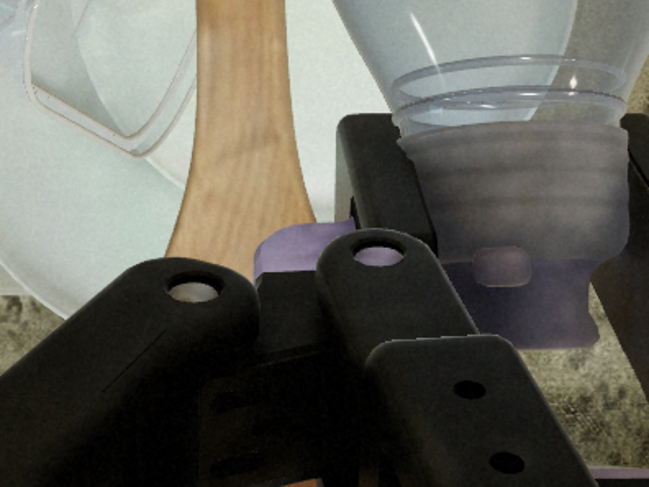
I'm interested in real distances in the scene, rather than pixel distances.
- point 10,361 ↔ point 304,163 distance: 25.5 cm
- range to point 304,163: 54.8 cm
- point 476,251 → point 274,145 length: 15.6 cm
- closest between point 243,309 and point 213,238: point 243,309
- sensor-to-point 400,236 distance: 13.0 cm
